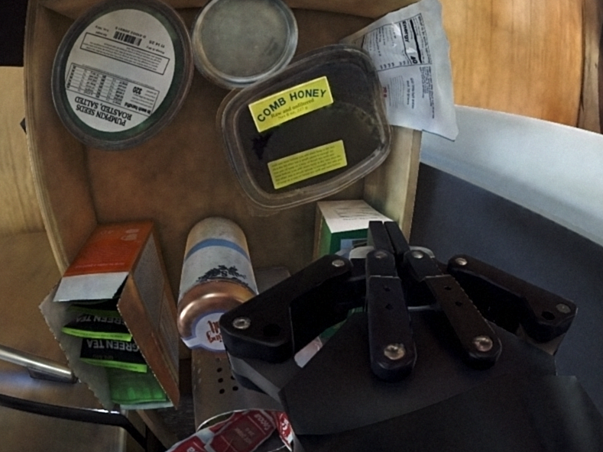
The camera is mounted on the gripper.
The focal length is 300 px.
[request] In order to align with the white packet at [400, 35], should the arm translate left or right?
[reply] right
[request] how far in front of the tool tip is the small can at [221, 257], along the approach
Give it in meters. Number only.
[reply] 0.047
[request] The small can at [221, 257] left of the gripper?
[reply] Yes
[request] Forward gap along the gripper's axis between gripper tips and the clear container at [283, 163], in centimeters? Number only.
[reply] 9.1
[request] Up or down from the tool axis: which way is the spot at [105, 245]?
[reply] down
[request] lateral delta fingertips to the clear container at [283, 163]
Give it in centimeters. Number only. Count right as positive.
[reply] -6.8
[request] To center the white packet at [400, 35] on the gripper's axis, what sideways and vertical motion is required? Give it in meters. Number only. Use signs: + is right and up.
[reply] [0.027, 0.128]
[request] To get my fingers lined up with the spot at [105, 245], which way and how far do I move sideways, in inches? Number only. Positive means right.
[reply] -9.2
